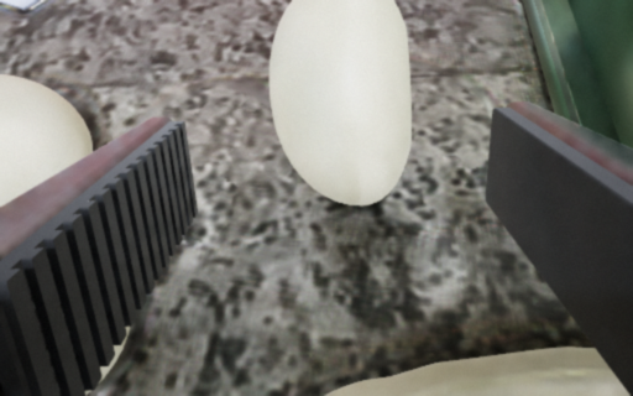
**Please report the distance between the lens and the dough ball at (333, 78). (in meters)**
0.120 m

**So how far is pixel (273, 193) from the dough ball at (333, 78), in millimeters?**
60 mm

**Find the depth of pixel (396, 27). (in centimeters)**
12.9 cm

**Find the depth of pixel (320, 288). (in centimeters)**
14.9 cm

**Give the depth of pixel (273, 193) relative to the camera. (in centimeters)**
17.1 cm

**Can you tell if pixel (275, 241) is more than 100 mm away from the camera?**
yes

